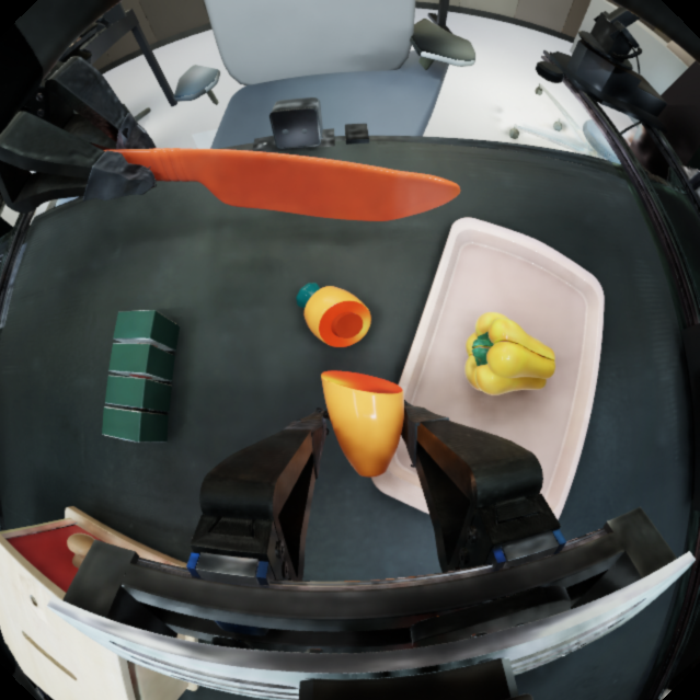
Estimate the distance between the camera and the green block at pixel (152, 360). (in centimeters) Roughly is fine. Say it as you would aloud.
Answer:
twenty centimetres
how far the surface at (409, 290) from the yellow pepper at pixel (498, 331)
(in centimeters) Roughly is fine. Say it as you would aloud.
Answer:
eight centimetres
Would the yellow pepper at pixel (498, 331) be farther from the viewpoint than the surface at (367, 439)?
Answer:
yes
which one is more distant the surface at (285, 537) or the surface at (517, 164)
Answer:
the surface at (517, 164)
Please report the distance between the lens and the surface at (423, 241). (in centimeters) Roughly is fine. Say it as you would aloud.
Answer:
twenty-four centimetres
